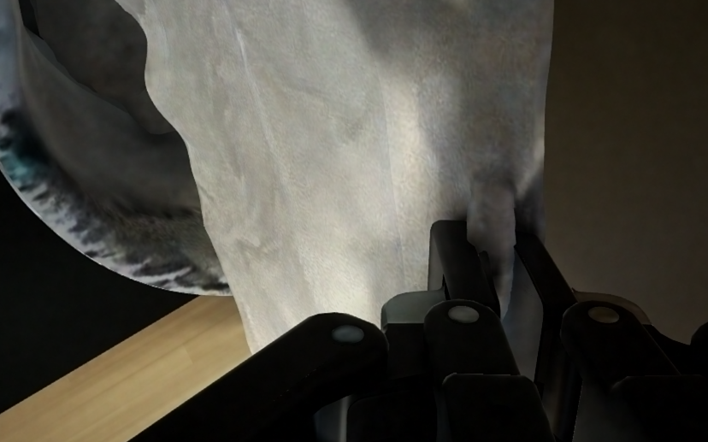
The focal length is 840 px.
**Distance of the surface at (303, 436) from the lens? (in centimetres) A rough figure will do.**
Seen from the camera, the surface at (303, 436) lies at a depth of 13 cm.

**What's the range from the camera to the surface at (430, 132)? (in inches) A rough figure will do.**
The surface at (430, 132) sits 7 in from the camera.

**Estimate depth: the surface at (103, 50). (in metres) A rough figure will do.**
The surface at (103, 50) sits 0.44 m from the camera.

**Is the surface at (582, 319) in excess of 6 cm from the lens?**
Yes

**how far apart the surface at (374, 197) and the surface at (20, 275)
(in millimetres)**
The surface at (374, 197) and the surface at (20, 275) sit about 531 mm from each other.

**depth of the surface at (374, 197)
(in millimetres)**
The distance from the camera to the surface at (374, 197) is 197 mm.

